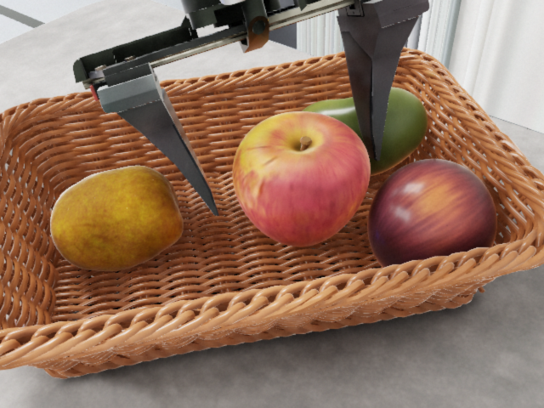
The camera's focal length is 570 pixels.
Prompt: Which is nearer in depth, point (284, 88) or the yellowish brown fruit @ (128, 206)?
Response: the yellowish brown fruit @ (128, 206)

Prompt: Is point (308, 167) farther from the camera than point (378, 181)? (yes/no)
Response: no

Prompt: How much distance lies between point (383, 365) and the yellowish brown fruit @ (128, 206), point to point? Give it in millimetres.
Response: 153 millimeters

Prompt: Which one's nearer, point (383, 365) or point (262, 85)?
Response: point (383, 365)

Prompt: what's the real distance point (403, 331) to point (284, 88)
Give it in millimetres.
Response: 175 millimeters

Prompt: What is the distance between the camera and point (231, 231)? Give it in millimetres.
Response: 344 millimeters

Prompt: Let me know the depth of point (403, 331). Give it in millimetres.
Response: 300 millimeters

